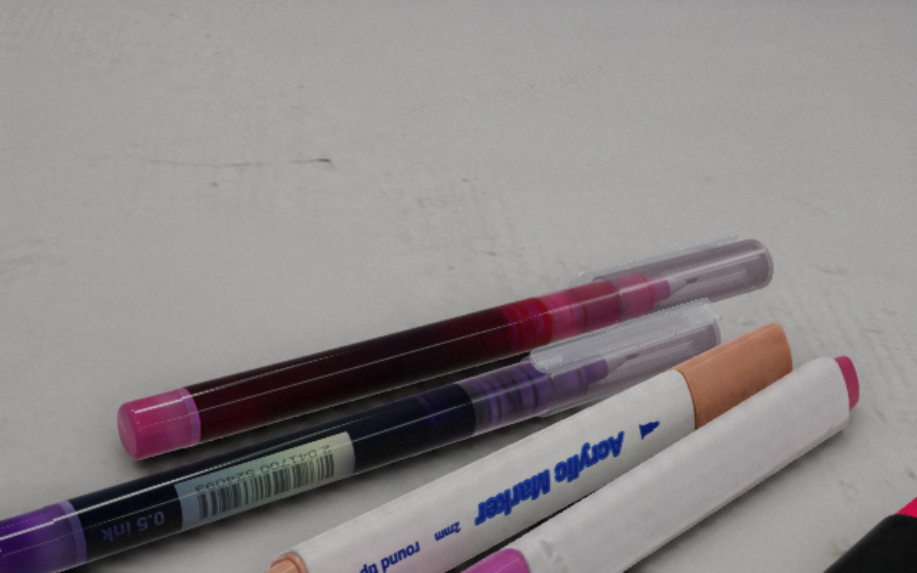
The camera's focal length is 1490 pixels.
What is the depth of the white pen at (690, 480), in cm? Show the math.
True size ≈ 1.4 cm
Edge pixels: (670, 446), (711, 514)
Size in pixels = √((711 - 670)² + (514 - 446)²) = 79 px
Depth = focal length × true size / size in pixels = 1490 × 1.4 / 79 = 26.4 cm
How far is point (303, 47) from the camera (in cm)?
39.2
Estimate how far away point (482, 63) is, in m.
0.400
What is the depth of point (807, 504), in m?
0.265
